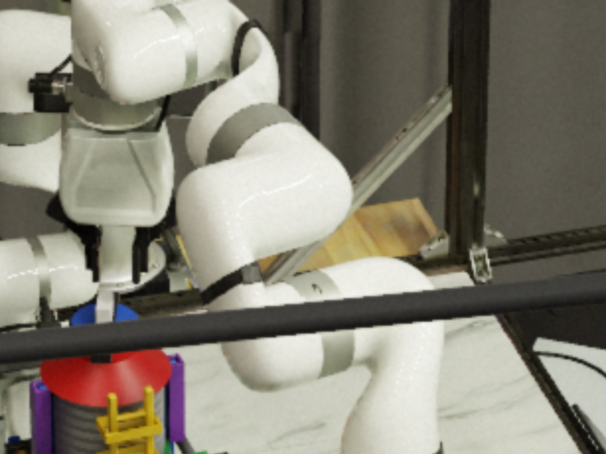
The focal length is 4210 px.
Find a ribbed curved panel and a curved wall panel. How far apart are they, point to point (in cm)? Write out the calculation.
Ribbed curved panel: pixel (42, 441), depth ≈ 404.8 cm
Curved wall panel: pixel (83, 429), depth ≈ 401.9 cm
Gap in the image plane ≈ 4.1 cm
Depth gap = 404.8 - 401.9 = 2.9 cm
Distance = √(gap in the image plane² + depth gap²) = √(4.1² + 2.9²) = 5.0 cm
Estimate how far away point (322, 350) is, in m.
3.528
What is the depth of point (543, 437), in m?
4.367
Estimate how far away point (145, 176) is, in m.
3.889
